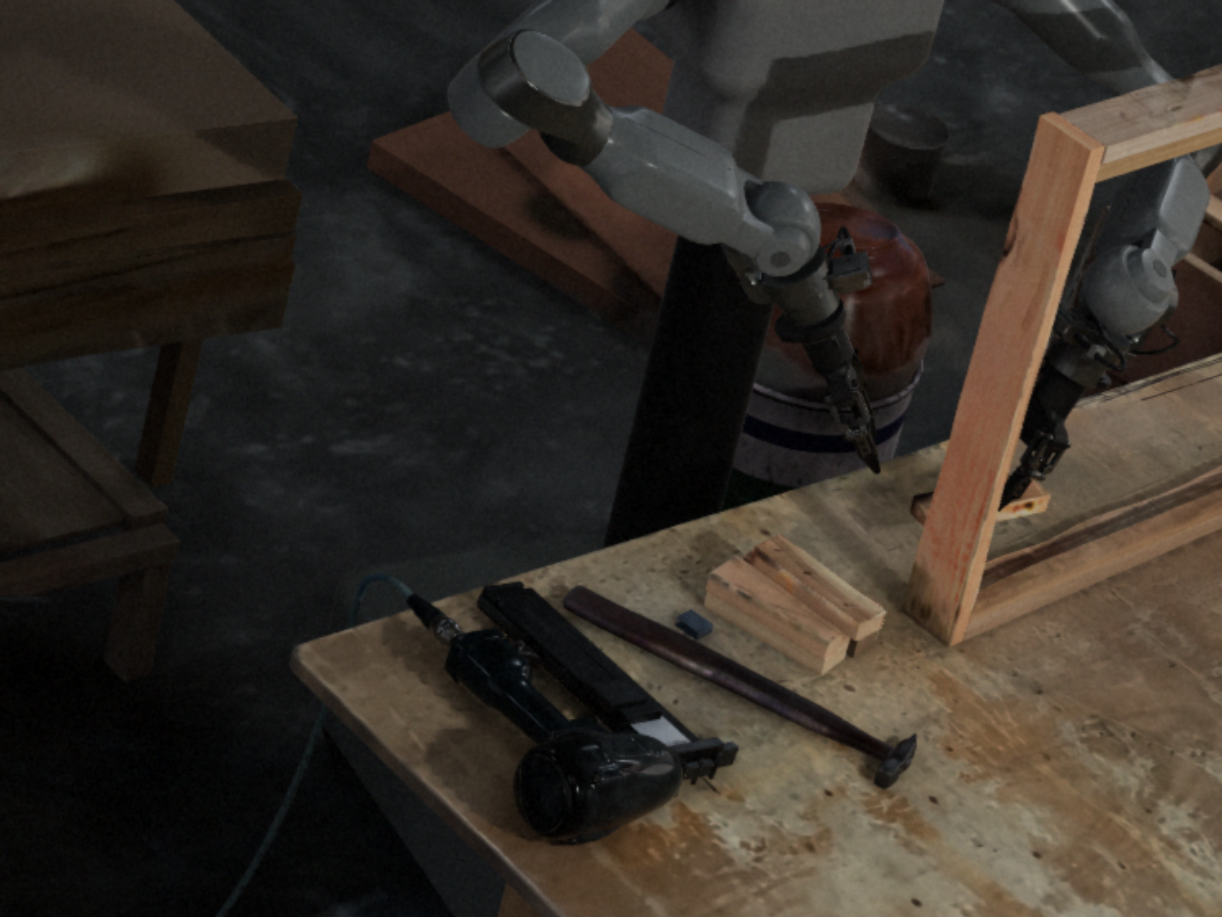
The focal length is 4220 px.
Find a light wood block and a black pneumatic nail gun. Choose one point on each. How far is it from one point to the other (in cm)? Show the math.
Light wood block: at (822, 594), depth ≈ 448.3 cm
Black pneumatic nail gun: at (598, 788), depth ≈ 410.4 cm
Offset in the image plane ≈ 28.1 cm
Depth offset = 448.3 - 410.4 = 37.9 cm
Total distance = √(offset in the image plane² + depth offset²) = √(28.1² + 37.9²) = 47.2 cm
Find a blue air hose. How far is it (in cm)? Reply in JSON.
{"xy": [242, 881], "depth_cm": 480.4}
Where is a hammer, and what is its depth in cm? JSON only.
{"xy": [621, 626], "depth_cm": 444.0}
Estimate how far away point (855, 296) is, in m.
5.440
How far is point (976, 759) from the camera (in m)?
4.423
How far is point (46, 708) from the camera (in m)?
5.356
